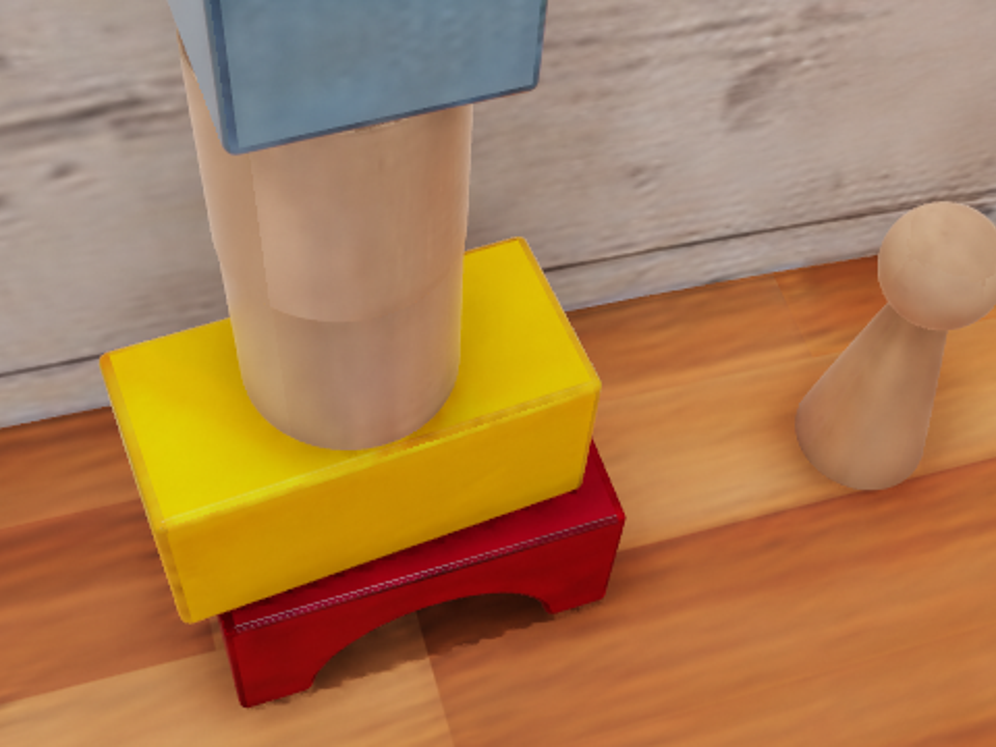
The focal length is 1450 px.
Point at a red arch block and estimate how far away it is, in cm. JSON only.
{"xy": [571, 530], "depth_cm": 21.6}
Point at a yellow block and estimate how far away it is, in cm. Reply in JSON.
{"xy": [227, 540], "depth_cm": 18.5}
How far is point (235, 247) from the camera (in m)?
0.154
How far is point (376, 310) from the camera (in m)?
0.159
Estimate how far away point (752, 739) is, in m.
0.233
